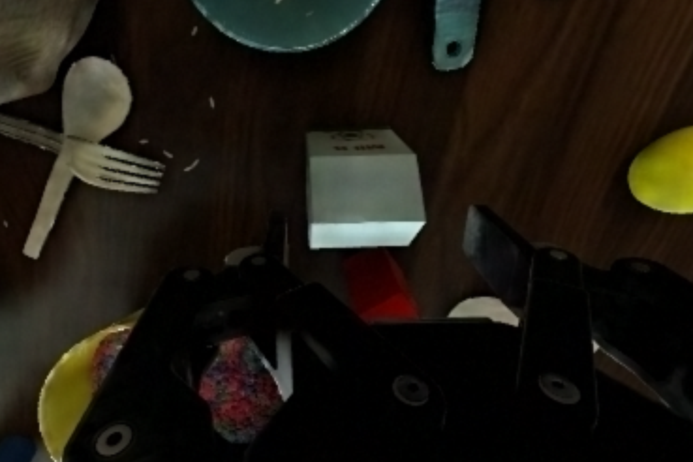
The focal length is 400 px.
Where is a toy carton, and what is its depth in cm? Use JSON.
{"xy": [385, 184], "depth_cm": 18.4}
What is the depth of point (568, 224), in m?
0.265
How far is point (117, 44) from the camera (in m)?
0.224
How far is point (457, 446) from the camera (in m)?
0.066
